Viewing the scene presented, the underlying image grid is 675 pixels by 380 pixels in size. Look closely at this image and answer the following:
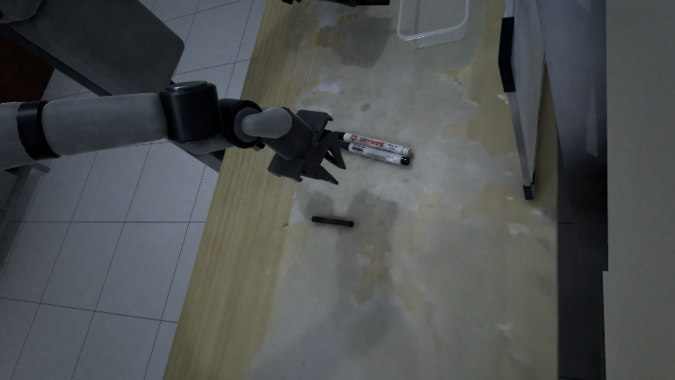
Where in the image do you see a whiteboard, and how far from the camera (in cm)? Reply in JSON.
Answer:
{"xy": [523, 33], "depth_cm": 47.3}

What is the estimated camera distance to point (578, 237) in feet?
3.431

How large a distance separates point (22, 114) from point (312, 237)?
1.406 ft

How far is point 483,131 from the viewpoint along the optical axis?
71.6 cm

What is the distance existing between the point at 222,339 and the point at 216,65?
71.80 inches

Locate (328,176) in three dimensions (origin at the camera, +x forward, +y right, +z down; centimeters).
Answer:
(69.2, -1.3, -1.9)

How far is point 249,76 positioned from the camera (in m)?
1.016

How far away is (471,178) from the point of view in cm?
69.5

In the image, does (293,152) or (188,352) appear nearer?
(293,152)

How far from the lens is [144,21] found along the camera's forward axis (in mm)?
936

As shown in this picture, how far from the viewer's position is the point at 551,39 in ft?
1.682

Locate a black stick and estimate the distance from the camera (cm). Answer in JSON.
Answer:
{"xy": [337, 222], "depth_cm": 75.9}

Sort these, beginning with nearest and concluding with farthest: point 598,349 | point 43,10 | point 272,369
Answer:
point 272,369 < point 43,10 < point 598,349

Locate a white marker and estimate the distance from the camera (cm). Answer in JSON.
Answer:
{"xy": [367, 142], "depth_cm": 78.7}

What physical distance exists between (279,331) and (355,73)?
466mm

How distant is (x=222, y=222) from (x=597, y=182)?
2.114ft

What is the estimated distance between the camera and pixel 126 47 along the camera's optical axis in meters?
0.907

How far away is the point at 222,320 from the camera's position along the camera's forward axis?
2.615 feet

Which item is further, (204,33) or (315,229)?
(204,33)

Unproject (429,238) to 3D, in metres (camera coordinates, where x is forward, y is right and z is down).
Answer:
(0.688, 0.131, 0.069)
